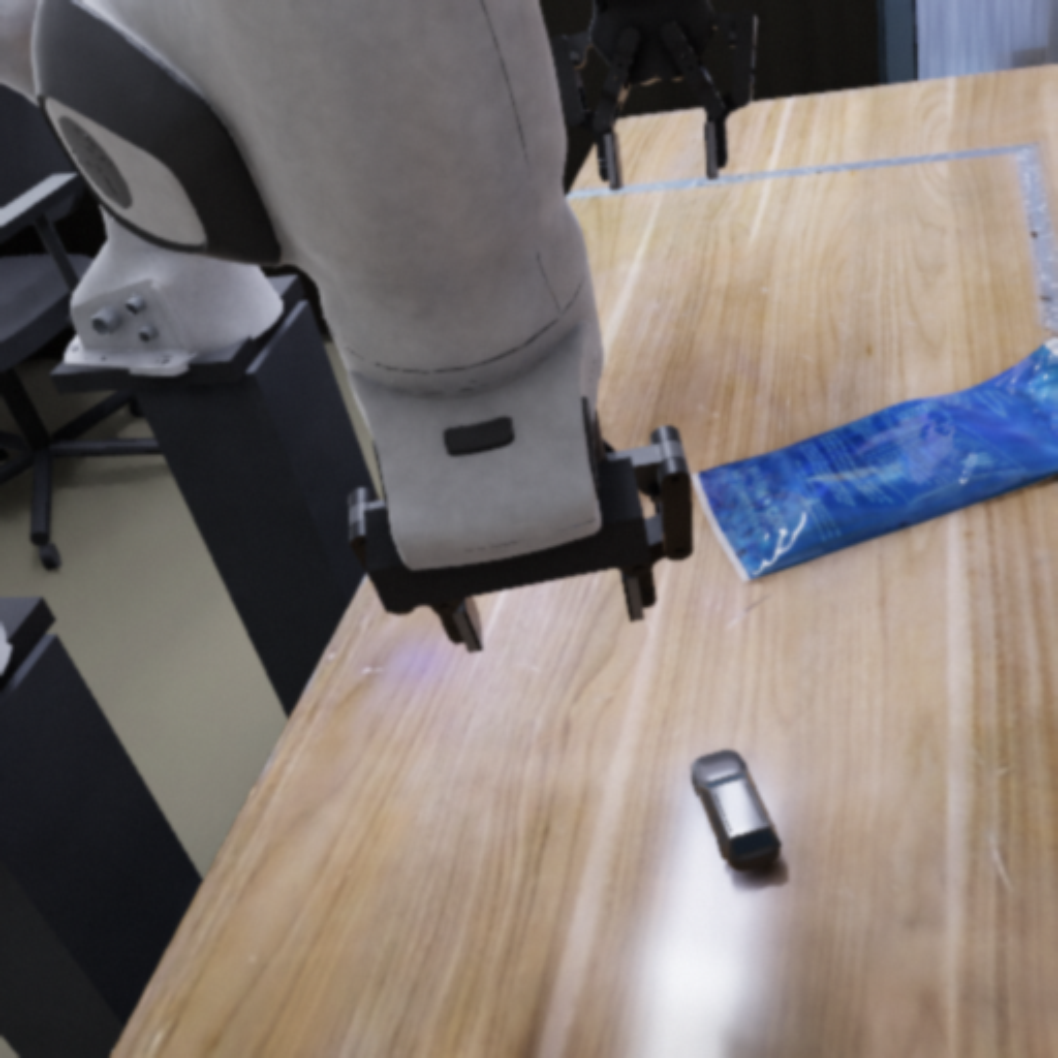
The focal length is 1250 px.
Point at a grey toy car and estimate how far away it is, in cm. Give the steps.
Location: (728, 775)
Opposite edges: (709, 821), (762, 799)
Apparent span = √((762 − 709)² + (821 − 799)²) = 57 px
Real span ≈ 2.9 cm
Depth = focal length × real span ÷ apparent span = 1250 × 2.9 ÷ 57 = 63.6 cm
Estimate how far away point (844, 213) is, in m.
1.166
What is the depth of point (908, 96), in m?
1.360
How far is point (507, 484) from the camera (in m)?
0.376
